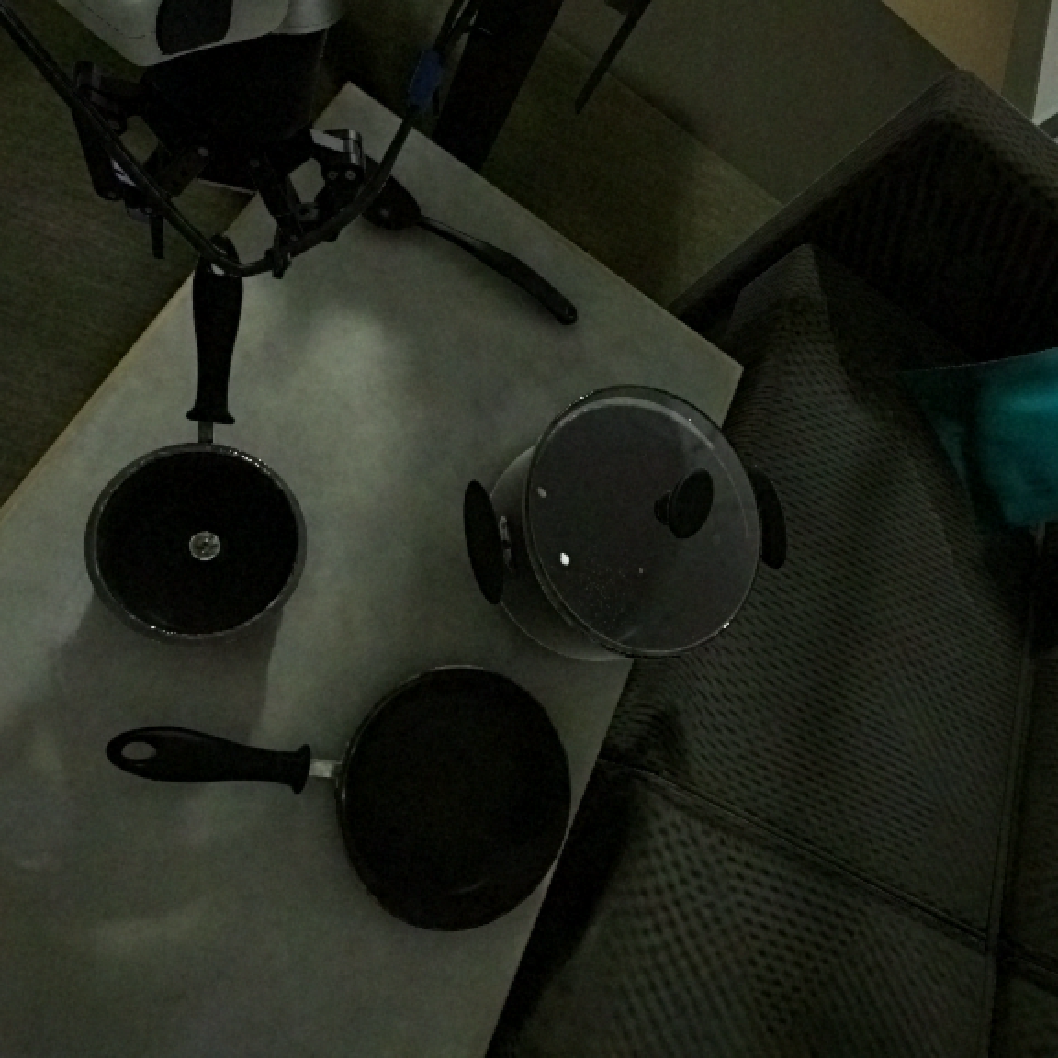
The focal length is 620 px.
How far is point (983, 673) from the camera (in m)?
0.831
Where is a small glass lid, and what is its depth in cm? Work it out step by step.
Location: (213, 517)
Opposite edges: (195, 443), (195, 646)
Size in the image = 646 - 443 = 203 px
Actual size ~ 14.9 cm
Distance = focal length * actual size / size in the image = 620 * 14.9 / 203 = 45.5 cm
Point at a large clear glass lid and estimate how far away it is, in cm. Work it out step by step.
Location: (662, 548)
Opposite edges: (580, 398), (703, 644)
Size in the image = sqrt((703 - 580)**2 + (644 - 398)**2) = 275 px
Actual size ~ 22.9 cm
Distance = focal length * actual size / size in the image = 620 * 22.9 / 275 = 51.6 cm
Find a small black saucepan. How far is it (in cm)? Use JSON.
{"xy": [217, 311], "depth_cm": 46.0}
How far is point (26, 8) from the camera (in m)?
1.032
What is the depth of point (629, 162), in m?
1.389
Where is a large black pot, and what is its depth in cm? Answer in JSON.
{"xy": [485, 537], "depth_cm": 48.2}
